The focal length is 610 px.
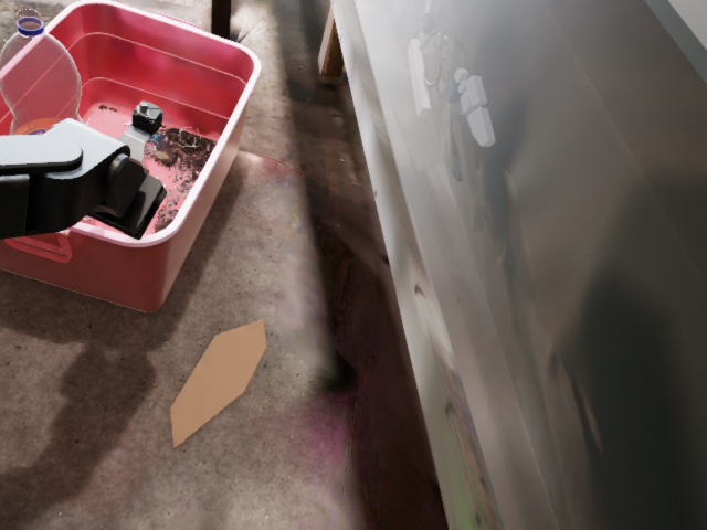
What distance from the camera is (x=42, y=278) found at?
0.939m

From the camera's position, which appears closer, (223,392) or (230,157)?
(223,392)

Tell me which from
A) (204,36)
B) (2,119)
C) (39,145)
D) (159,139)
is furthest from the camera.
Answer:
(159,139)

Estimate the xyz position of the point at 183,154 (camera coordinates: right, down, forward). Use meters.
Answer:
(-0.324, -0.212, 1.175)

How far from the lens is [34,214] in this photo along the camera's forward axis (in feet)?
1.740

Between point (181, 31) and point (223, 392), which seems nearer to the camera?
point (223, 392)

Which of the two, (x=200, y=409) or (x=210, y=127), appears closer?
(x=200, y=409)

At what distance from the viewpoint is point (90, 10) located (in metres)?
1.065

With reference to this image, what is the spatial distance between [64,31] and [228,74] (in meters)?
0.275

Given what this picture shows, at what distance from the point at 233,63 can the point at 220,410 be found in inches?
24.11

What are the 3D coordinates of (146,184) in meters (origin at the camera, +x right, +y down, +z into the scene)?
(-0.228, -0.088, 0.676)

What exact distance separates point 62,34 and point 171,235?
475 millimetres

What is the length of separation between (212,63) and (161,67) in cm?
10.2

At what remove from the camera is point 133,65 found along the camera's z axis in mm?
1145

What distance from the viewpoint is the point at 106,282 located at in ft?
2.954

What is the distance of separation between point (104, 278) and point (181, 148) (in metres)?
0.378

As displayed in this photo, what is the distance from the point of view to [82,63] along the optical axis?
1117 mm

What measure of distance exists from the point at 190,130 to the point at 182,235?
14.15 inches

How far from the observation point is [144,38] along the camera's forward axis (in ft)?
3.618

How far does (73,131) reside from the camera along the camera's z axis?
56.6 cm

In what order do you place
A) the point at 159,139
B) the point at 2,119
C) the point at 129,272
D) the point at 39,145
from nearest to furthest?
the point at 39,145
the point at 129,272
the point at 2,119
the point at 159,139

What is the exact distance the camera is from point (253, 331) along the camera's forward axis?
99.2cm

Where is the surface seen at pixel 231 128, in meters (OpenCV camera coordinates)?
(-0.190, -0.212, 0.954)
